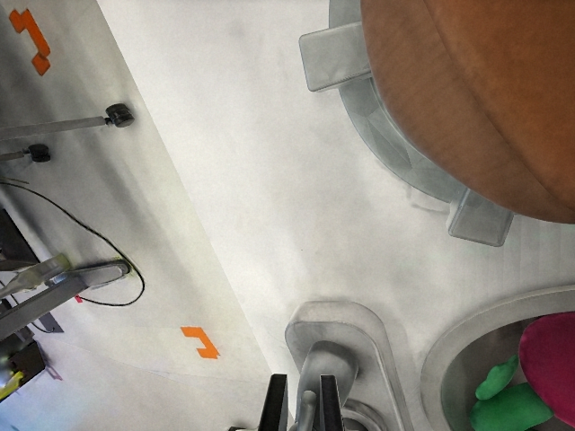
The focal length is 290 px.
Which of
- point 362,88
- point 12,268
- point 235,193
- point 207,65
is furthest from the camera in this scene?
point 12,268

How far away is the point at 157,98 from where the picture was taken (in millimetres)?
165

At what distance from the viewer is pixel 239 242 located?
18.3 centimetres

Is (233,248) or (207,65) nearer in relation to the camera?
(207,65)

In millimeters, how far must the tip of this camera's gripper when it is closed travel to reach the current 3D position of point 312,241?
71

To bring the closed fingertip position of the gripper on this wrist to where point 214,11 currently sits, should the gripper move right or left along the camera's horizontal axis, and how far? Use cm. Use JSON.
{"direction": "left", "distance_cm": 3.9}

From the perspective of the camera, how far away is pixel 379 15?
0.143 ft

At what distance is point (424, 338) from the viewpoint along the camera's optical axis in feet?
0.496

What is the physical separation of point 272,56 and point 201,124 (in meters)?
0.054

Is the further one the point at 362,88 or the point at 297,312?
the point at 297,312

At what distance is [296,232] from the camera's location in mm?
160

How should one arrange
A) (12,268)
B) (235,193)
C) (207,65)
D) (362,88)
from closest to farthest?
(362,88), (207,65), (235,193), (12,268)

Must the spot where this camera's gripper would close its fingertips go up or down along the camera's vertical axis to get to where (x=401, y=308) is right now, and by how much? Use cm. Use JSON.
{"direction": "up", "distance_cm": 2.9}

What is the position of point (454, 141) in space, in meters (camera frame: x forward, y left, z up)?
(0.043, -0.025, 0.011)

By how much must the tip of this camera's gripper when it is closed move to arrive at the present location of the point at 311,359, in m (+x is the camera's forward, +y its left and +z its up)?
(0.027, -0.006, 0.001)

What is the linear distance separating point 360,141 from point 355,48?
1.68 inches

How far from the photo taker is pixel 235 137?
153 millimetres

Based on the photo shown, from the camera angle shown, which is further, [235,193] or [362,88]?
[235,193]

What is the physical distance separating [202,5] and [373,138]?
0.097 meters

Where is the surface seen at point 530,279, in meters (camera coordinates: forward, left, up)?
(0.116, -0.102, -0.027)

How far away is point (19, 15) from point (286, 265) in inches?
44.26

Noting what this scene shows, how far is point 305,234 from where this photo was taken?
0.158 meters

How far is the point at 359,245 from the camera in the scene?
0.146m

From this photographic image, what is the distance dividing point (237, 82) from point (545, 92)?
129 millimetres

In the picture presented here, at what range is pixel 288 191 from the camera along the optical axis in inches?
5.97

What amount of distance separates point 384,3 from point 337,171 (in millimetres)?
94

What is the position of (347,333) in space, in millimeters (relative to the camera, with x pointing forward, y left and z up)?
(153, -32, -62)
